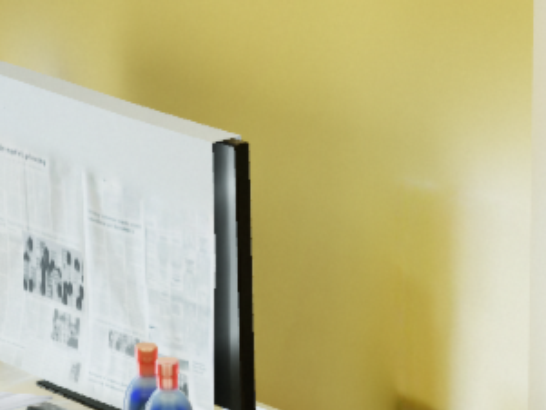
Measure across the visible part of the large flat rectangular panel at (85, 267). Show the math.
Actual size ≈ 51.9 cm
Edges: (73, 391), (102, 92)
Size in the image = sqrt((102 - 73)^2 + (391 - 92)^2) = 300 px
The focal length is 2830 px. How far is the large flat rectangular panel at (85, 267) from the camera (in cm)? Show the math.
Distance from the camera = focal length * actual size / size in the image = 2830 * 51.9 / 300 = 489.6 cm
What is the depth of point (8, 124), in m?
4.834
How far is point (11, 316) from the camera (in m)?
4.955
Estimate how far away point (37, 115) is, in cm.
475.5
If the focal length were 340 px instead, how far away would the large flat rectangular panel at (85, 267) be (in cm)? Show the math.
Distance from the camera = focal length * actual size / size in the image = 340 * 51.9 / 300 = 58.8 cm
